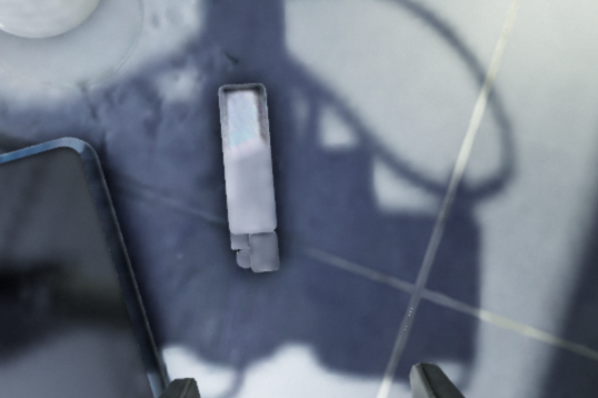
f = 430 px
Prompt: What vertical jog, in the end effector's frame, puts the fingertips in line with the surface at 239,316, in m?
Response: 0.051 down

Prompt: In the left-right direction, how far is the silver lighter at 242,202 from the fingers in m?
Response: 0.023 left

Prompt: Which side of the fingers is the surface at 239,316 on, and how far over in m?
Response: 0.025 left

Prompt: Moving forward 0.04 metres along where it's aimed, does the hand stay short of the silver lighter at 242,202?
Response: Yes

